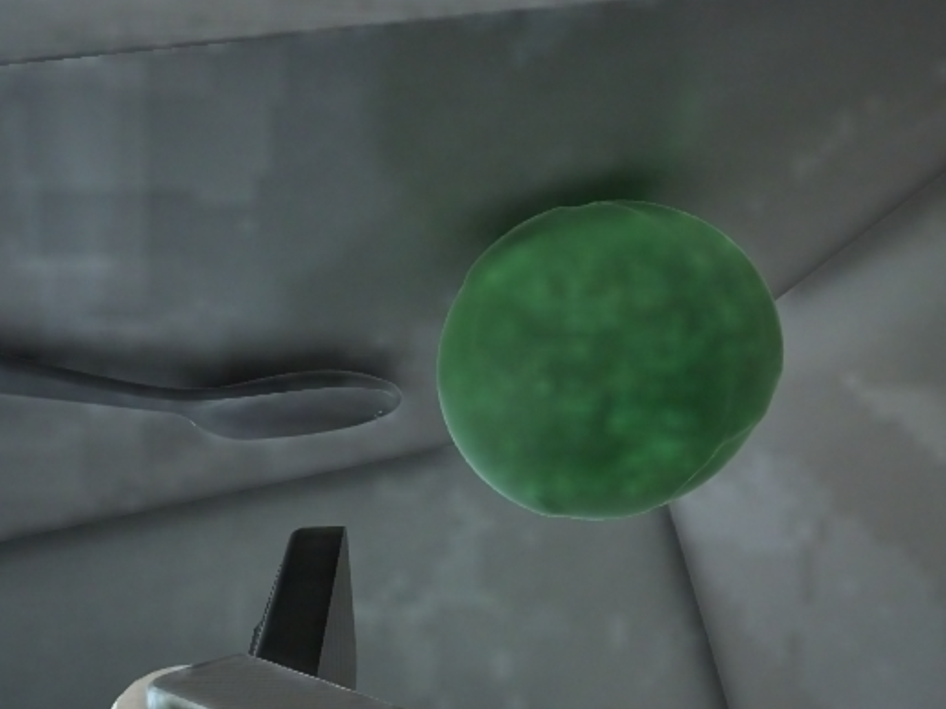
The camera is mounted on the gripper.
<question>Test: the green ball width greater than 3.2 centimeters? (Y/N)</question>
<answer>Y.</answer>
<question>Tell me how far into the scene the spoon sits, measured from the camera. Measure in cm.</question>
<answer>About 23.4 centimeters.</answer>
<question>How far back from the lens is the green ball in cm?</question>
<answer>About 21.7 centimeters.</answer>
